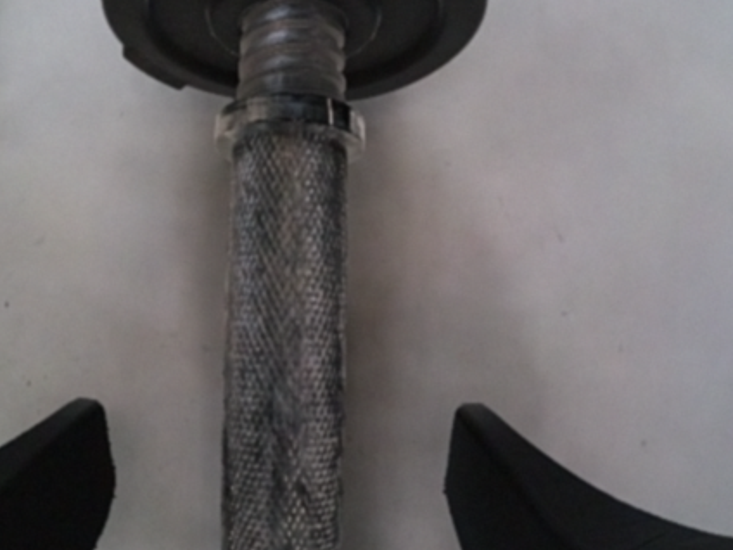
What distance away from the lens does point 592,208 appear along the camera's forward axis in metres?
0.174

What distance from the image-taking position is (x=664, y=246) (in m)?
0.175

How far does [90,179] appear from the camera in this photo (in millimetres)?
151

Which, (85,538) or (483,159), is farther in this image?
(483,159)

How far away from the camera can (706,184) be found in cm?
18.5

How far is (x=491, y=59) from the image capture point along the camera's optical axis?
0.601 ft

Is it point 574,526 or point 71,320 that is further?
point 71,320

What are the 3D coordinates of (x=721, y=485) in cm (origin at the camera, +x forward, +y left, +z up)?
(15.6, -12.4, -7.5)

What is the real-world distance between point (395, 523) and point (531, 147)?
124mm

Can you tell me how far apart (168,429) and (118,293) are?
0.041m

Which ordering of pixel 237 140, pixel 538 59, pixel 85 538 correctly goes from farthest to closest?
pixel 538 59 → pixel 237 140 → pixel 85 538

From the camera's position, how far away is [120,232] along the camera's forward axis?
0.149 m

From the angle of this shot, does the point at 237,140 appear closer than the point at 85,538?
No

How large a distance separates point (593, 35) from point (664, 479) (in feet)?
0.544

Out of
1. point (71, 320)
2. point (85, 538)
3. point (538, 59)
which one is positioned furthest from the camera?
point (538, 59)

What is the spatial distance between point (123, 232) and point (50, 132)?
0.149 ft

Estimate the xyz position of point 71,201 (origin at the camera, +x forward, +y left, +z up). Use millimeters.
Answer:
(148, 88, 21)

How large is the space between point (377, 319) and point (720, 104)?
0.178 metres

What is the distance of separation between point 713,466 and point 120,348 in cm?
19.3

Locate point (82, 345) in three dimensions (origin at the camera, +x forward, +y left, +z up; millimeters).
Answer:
(139, 78, -21)

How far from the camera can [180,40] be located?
128 millimetres

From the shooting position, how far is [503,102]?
179 mm

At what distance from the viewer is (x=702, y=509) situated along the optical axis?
15.3 centimetres
